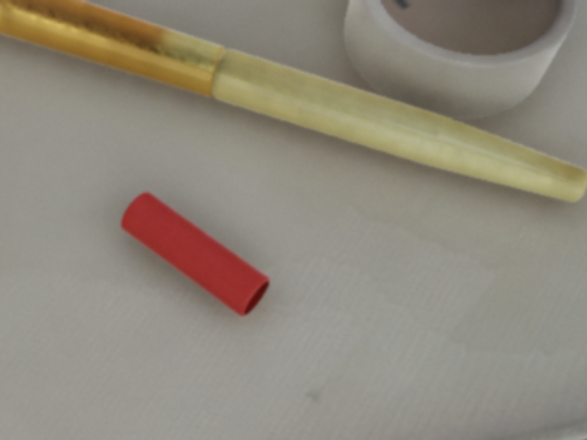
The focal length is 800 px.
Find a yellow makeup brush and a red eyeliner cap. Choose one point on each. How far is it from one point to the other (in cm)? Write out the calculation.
Yellow makeup brush: at (92, 37), depth ≈ 16.9 cm
Red eyeliner cap: at (155, 214), depth ≈ 15.2 cm
Gap in the image plane ≈ 4.2 cm
Depth gap = 16.9 - 15.2 = 1.7 cm
Total distance = sqrt(gap in the image plane^2 + depth gap^2) = sqrt(4.2^2 + 1.7^2) = 4.5 cm
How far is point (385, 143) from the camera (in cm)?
16.6
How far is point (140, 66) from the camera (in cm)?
17.0
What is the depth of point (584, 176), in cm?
16.2
